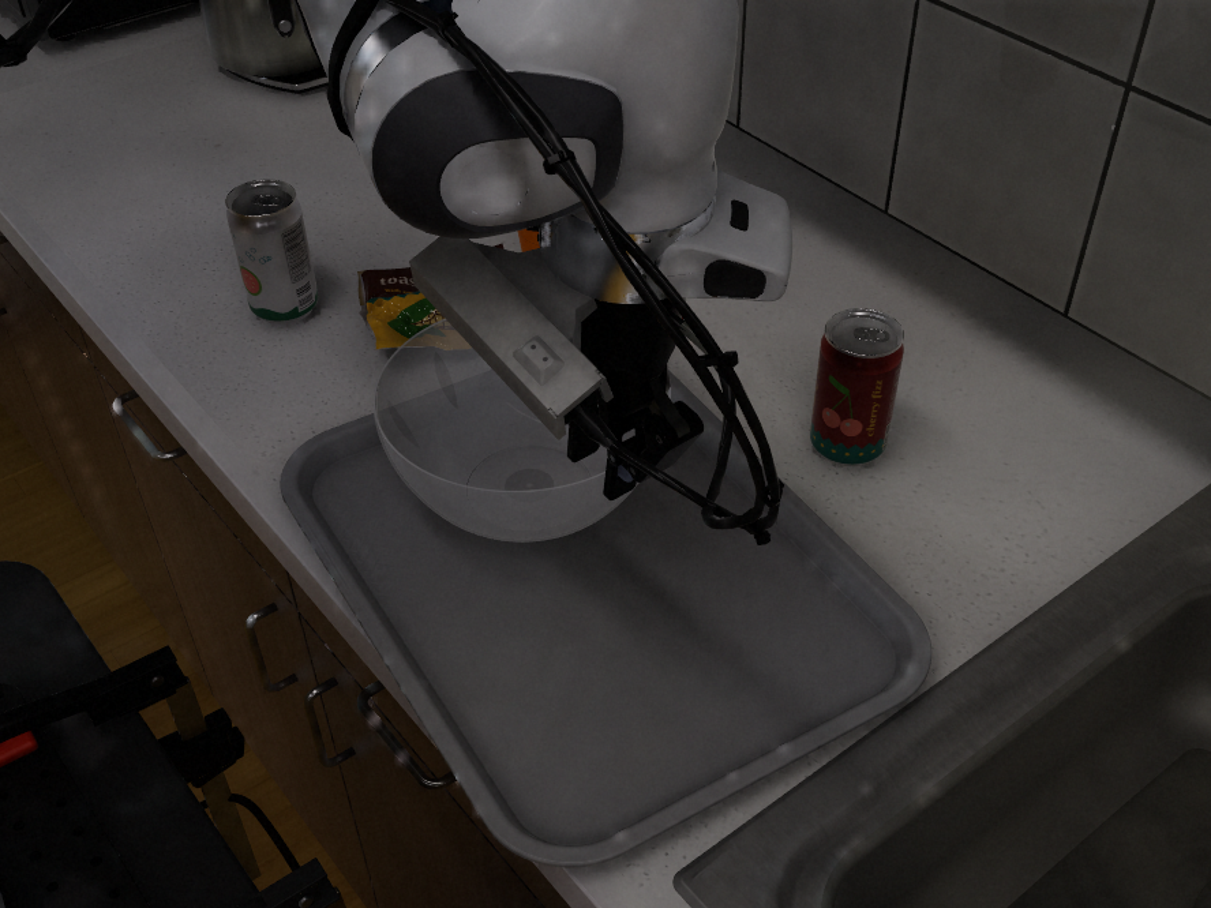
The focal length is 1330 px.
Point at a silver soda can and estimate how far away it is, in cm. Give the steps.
Location: (273, 276)
Edge pixels: (256, 180), (291, 322)
Size in the image = √((291 - 256)² + (322 - 180)²) = 146 px
True size ≈ 11.4 cm
Depth = focal length × true size / size in the image = 1330 × 11.4 / 146 = 103.8 cm
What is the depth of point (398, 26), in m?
0.565
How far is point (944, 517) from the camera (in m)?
0.932
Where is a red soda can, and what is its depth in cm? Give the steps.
Location: (840, 402)
Edge pixels: (842, 466), (868, 309)
Size in the image = √((868 - 842)² + (466 - 309)²) = 159 px
True size ≈ 11.3 cm
Depth = focal length × true size / size in the image = 1330 × 11.3 / 159 = 94.5 cm
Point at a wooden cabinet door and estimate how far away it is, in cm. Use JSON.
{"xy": [63, 412], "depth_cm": 167.8}
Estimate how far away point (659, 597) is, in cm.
87.5
